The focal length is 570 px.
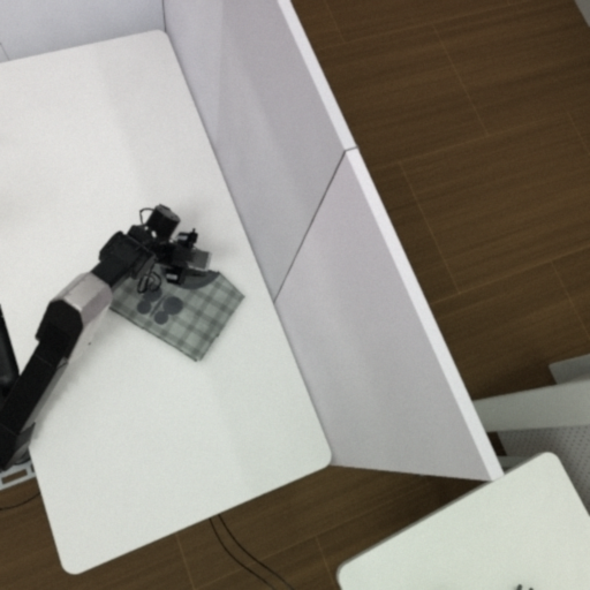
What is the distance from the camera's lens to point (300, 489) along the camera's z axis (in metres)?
1.97

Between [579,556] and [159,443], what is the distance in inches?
39.23

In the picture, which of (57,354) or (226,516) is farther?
(226,516)

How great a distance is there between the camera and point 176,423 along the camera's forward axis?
125.2 centimetres

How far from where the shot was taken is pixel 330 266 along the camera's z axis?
0.87 meters

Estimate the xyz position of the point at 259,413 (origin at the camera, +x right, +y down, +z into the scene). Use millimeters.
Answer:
(-80, 268, 1285)

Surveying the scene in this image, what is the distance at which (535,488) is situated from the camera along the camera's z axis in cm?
133.7

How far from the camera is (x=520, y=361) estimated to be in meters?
2.22

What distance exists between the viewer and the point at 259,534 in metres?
1.91

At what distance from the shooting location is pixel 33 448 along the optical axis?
119.4 cm

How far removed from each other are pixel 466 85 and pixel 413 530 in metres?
2.00

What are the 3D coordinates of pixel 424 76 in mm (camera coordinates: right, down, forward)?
(575, -969, 2512)

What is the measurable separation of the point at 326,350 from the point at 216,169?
62.1 cm

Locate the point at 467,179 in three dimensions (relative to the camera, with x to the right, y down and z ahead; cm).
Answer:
(73.2, -49.2, 240.4)

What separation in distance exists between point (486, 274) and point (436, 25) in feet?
3.93

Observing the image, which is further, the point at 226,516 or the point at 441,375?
the point at 226,516

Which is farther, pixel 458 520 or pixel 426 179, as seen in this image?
pixel 426 179

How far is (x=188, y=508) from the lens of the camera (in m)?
1.21

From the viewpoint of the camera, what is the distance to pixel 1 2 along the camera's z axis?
1261 mm

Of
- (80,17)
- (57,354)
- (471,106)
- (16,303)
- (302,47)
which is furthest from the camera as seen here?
(471,106)

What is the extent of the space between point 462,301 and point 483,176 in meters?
0.57

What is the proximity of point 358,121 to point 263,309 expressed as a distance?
134.4cm

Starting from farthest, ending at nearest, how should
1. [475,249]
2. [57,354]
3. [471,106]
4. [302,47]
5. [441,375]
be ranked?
1. [471,106]
2. [475,249]
3. [57,354]
4. [302,47]
5. [441,375]
